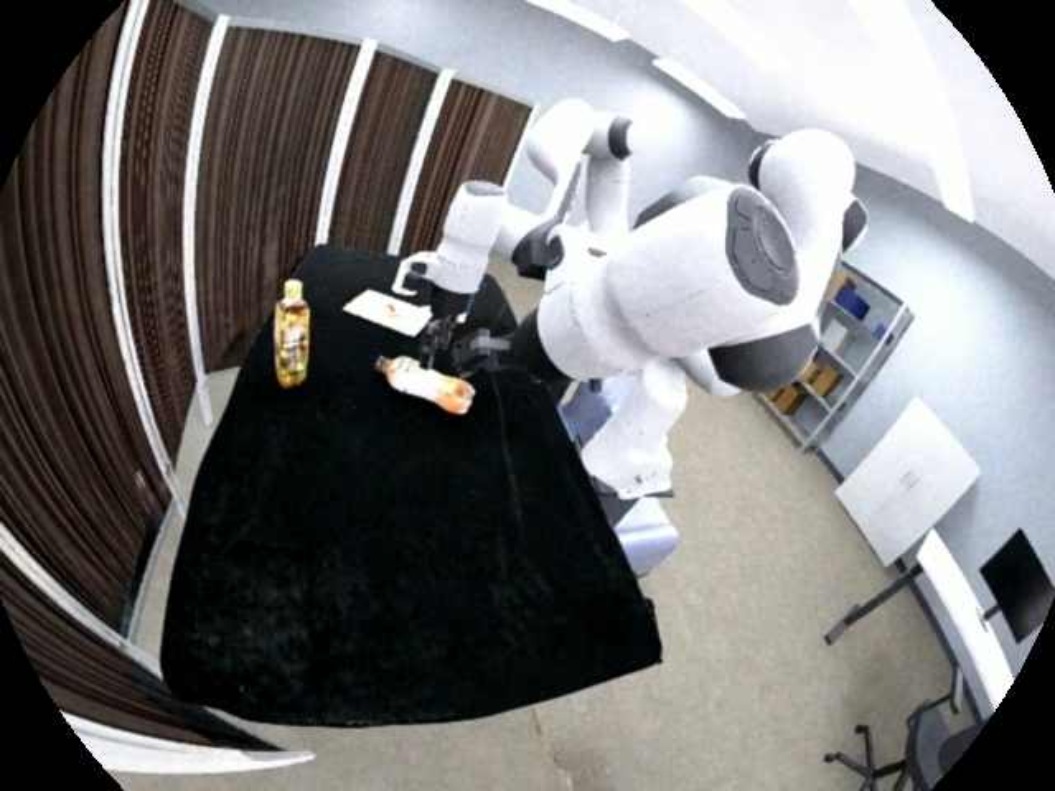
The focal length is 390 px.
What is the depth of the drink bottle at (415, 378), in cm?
79.2
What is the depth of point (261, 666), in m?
0.30
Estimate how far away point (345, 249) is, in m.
1.23
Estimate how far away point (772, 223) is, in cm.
16.8
